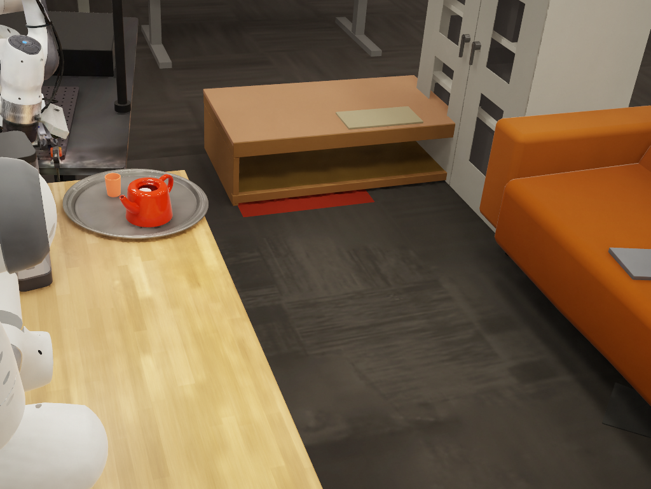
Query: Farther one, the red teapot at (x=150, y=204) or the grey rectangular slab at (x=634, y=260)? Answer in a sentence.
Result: The grey rectangular slab is further.
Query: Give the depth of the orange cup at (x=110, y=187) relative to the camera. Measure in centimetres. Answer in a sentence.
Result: It's 206cm away.
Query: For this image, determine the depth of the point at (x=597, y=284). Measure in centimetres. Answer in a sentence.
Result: The depth is 255cm.
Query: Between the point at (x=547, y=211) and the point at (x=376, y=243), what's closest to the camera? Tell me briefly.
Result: The point at (x=547, y=211).
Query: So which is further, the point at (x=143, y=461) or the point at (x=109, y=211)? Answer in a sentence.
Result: The point at (x=109, y=211), it's more distant.
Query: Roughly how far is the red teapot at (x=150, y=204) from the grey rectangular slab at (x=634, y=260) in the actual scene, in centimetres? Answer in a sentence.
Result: It's about 148cm.
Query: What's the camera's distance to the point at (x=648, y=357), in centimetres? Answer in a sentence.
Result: Its depth is about 237cm.
